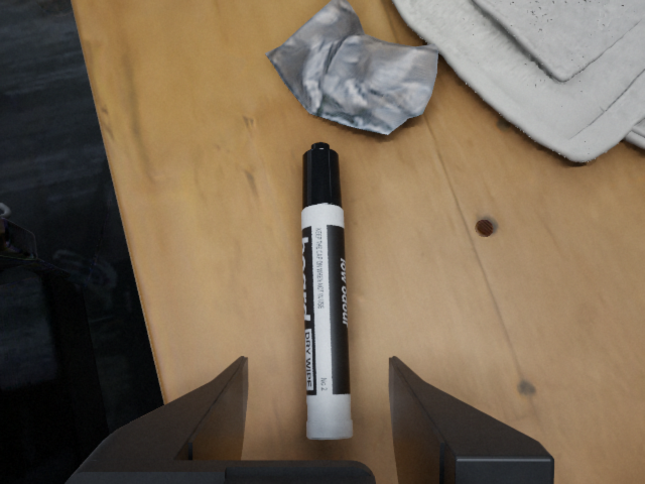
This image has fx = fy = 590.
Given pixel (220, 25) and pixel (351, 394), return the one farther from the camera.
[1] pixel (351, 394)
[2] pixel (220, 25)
2
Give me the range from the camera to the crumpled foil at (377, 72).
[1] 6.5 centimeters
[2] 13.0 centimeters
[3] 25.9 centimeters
3
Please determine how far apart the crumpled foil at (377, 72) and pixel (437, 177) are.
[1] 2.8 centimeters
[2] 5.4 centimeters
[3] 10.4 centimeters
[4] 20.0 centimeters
2
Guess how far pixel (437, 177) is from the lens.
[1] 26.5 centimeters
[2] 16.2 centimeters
1
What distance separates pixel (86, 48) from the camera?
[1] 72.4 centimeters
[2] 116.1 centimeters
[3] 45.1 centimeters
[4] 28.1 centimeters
4
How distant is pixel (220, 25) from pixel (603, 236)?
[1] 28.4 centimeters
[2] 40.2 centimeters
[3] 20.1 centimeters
3
